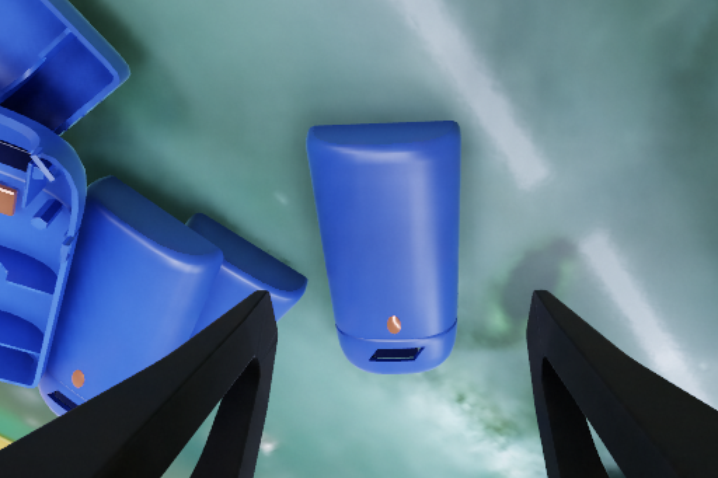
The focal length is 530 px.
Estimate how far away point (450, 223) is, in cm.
15.0
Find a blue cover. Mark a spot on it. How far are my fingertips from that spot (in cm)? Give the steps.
Where the fingertips would meet: at (401, 311), depth ≈ 11.9 cm
Blue cover: at (394, 310), depth ≈ 16.4 cm
Forward = object depth − fingertip depth = 16.4 − 11.9 = 4.5 cm
Right of the fingertips ≈ -0.2 cm
Down from the fingertips ≈ 0.5 cm
Total distance = √(forward² + right² + down²) = √(4.5² + (-0.2)² + 0.5²) = 4.5 cm
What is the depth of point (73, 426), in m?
0.065
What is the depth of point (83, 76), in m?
0.135
